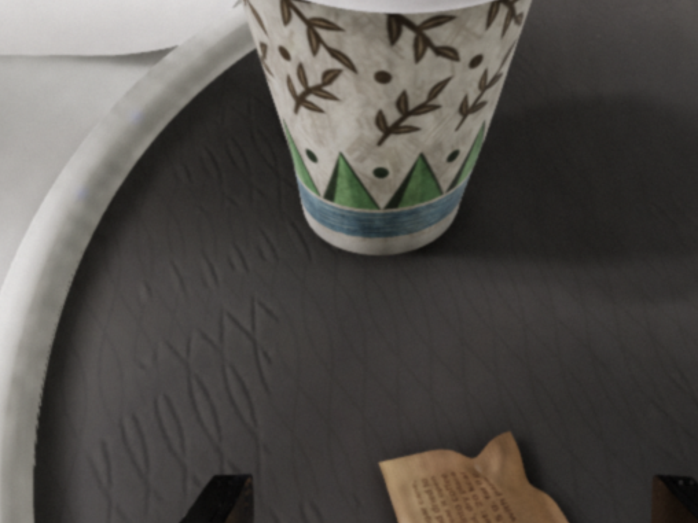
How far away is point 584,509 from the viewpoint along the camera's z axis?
0.704ft

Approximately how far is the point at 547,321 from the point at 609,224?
4.8cm

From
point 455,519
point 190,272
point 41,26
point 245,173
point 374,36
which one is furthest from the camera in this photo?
point 41,26

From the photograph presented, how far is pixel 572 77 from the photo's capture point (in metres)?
0.321

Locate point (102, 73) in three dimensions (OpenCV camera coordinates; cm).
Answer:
(-10.5, -8.0, 35.4)

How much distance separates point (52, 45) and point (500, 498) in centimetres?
27.3

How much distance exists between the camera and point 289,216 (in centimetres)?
27.9

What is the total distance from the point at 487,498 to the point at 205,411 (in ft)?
0.268

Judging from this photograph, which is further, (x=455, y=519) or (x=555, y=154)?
(x=555, y=154)

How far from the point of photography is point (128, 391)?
23.9 cm

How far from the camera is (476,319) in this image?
0.827 ft

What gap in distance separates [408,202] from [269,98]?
10.1 centimetres

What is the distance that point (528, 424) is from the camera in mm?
230

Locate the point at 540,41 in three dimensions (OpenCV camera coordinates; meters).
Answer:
(0.080, -0.092, 0.336)

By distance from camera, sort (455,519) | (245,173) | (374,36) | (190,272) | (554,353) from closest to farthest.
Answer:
(374,36), (455,519), (554,353), (190,272), (245,173)

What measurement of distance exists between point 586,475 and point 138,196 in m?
0.171

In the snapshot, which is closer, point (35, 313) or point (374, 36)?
point (374, 36)

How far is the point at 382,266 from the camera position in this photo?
265 mm

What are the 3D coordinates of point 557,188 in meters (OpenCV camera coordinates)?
(0.073, -0.026, 0.285)

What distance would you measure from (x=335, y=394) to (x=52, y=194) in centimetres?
11.4

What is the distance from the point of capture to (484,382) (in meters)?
0.239

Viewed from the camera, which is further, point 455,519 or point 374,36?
point 455,519

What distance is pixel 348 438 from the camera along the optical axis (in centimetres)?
22.9
